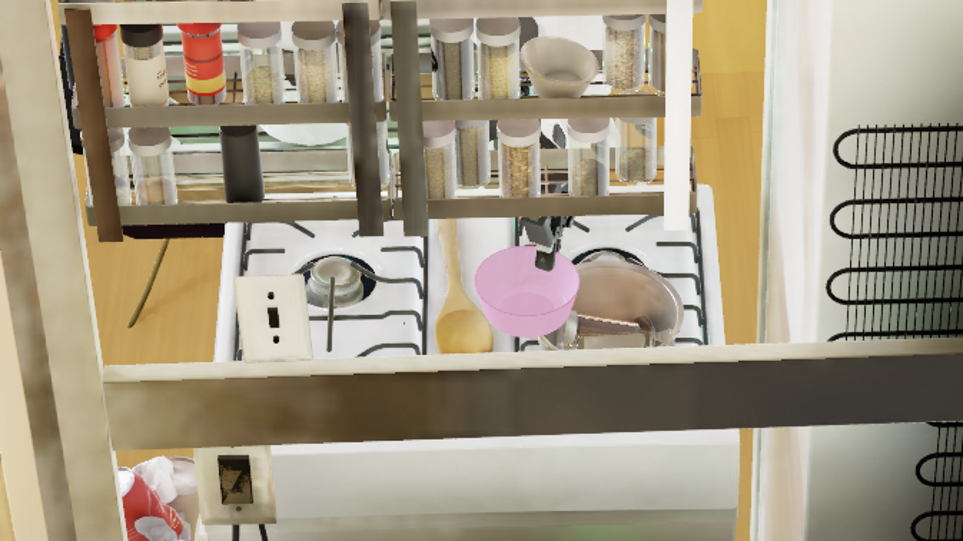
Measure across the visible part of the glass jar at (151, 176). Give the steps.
True size ≈ 4.2 cm
Edge pixels: (133, 179), (174, 174)
Apparent size = √((174 - 133)² + (179 - 174)²) = 41 px
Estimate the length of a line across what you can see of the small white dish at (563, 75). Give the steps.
True size ≈ 7.9 cm
Edge pixels: (523, 67), (599, 67)
Apparent size = 599 - 523 = 76 px
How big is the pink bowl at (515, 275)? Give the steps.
True size ≈ 11.3 cm
Edge pixels: (476, 291), (576, 291)
Apparent size = 576 - 476 = 100 px
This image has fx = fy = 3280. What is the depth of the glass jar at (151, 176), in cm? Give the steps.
Distance = focal length · true size / apparent size = 3280 · 4.2 / 41 = 336.0 cm
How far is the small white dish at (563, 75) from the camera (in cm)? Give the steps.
Distance = focal length · true size / apparent size = 3280 · 7.9 / 76 = 340.9 cm
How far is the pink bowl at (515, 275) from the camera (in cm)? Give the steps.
Distance = focal length · true size / apparent size = 3280 · 11.3 / 100 = 370.6 cm
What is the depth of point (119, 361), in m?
5.278
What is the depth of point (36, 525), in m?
3.396
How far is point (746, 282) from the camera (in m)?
5.393
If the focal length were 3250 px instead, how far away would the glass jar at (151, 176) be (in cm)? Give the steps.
Distance = focal length · true size / apparent size = 3250 · 4.2 / 41 = 332.9 cm
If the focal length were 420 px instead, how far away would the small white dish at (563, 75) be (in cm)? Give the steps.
Distance = focal length · true size / apparent size = 420 · 7.9 / 76 = 43.7 cm
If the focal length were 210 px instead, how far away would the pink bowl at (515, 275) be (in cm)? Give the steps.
Distance = focal length · true size / apparent size = 210 · 11.3 / 100 = 23.7 cm
